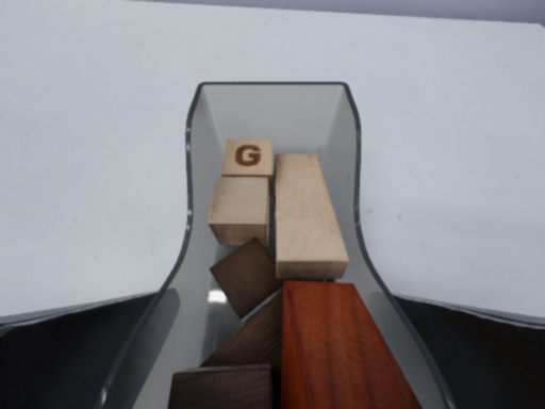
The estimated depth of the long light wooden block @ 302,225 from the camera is 10 cm.
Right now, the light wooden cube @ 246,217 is 3 cm from the gripper tips.
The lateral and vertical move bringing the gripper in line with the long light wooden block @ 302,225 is 1 cm right and 2 cm up.
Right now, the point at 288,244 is 2 cm from the gripper tips.
